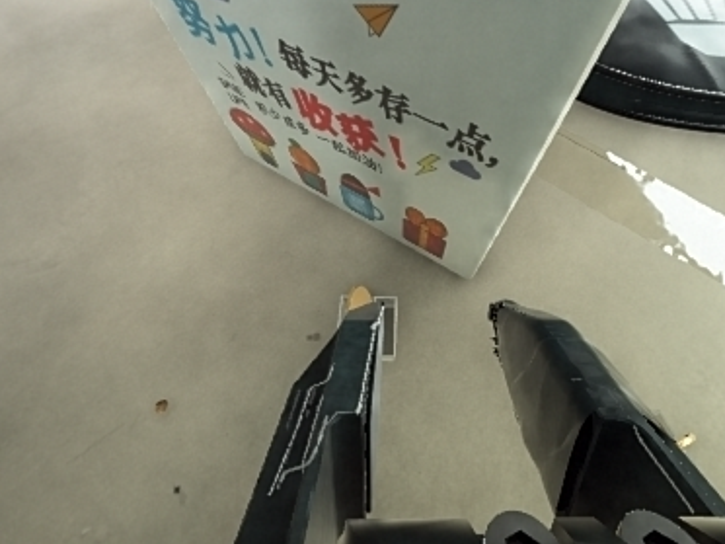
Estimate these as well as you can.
what is distance of the spot at pixel (392, 234) to the camera
Options: 8in | 16in | 23in | 11in

8in

Which way and how far, horizontally and vertically, to line the fingers up with the spot at pixel (704, 2)?
Options: 8in to the right, then 5in up | 8in to the left, then 5in up | 8in to the right, then 5in down | 8in to the left, then 5in down

8in to the right, then 5in up

The spot at pixel (392, 234) is on the left or the right of the end effector?
Options: left | right

left

